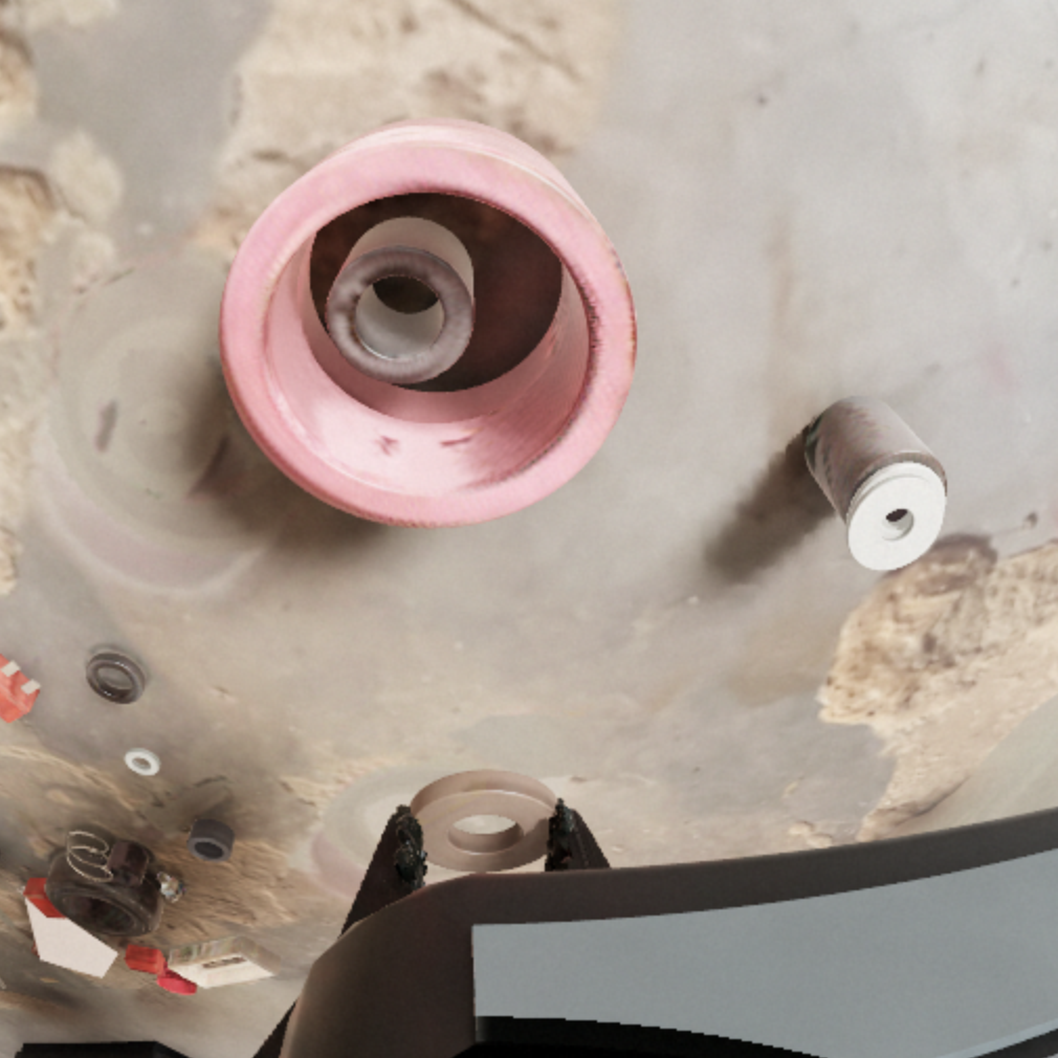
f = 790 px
Operator: Which is farther out, the large dark ring at x=103, y=914 or the brown washer at x=436, y=809?
Robot: The large dark ring.
Operator: How broad is the grey bushing at x=365, y=346?
Robot: Roughly 0.027 m.
Operator: Give me the range from the camera to the grey bushing at x=365, y=346.
Robot: Roughly 0.148 m.
